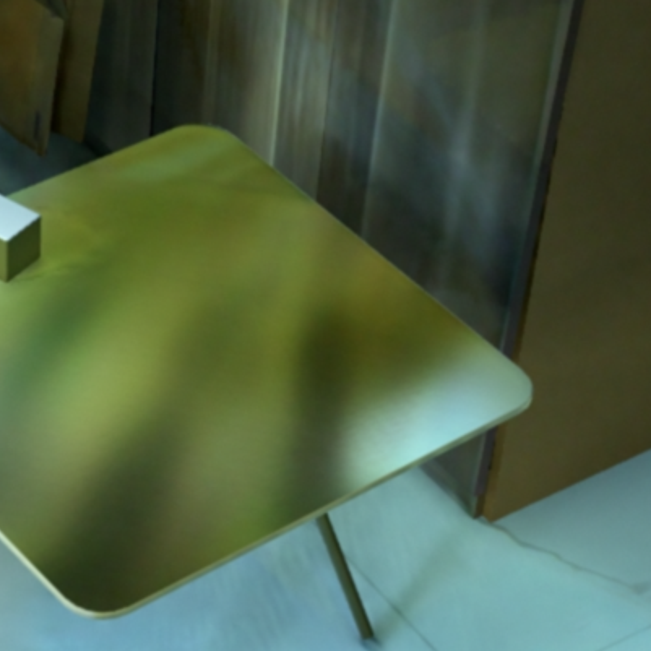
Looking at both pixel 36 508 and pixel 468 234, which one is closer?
pixel 36 508

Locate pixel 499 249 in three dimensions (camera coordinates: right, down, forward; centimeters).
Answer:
(22.1, -9.7, 344.0)

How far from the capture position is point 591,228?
3.459m

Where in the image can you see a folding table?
(138,364)

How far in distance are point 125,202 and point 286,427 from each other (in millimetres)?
455

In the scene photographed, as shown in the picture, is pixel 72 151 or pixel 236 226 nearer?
pixel 236 226

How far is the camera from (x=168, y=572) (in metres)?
2.929

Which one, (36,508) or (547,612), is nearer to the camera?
(36,508)

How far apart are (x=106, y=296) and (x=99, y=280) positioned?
3.2cm

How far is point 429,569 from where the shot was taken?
11.942ft

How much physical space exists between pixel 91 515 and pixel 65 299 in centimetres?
37.3

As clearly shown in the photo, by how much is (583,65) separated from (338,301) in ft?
1.347

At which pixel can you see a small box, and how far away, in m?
(12, 229), 3.249 m

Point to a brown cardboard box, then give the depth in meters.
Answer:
(56, 20), 3.888 meters

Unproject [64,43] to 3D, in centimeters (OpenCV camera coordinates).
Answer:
(-38.5, -41.6, 398.1)

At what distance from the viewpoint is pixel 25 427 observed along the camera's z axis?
3.085 meters

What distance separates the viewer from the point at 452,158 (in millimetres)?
3459

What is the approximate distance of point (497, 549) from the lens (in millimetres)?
3681

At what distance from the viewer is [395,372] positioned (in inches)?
126.47

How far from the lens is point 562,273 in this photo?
347.8cm
